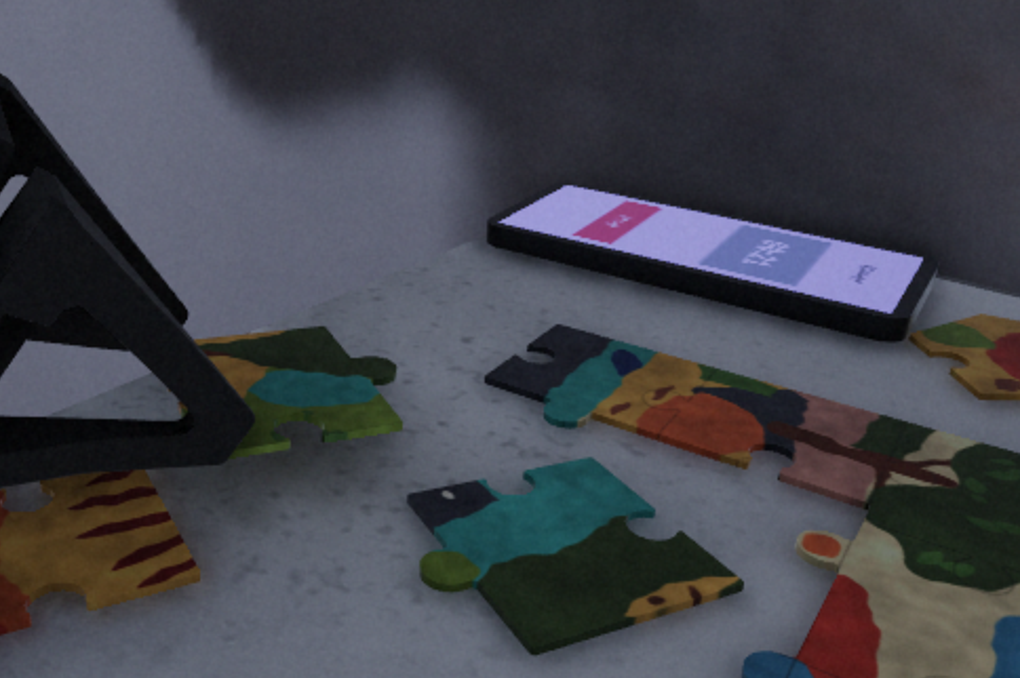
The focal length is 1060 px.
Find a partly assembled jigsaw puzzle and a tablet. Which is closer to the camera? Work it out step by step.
Partly assembled jigsaw puzzle: pixel (852, 443), depth ≈ 29.5 cm
Tablet: pixel (869, 306), depth ≈ 36.8 cm
Compare the depths: 29.5 < 36.8
Closer: partly assembled jigsaw puzzle
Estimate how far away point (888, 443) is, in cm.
29.6
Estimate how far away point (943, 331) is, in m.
0.37
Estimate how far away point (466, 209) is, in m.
0.58
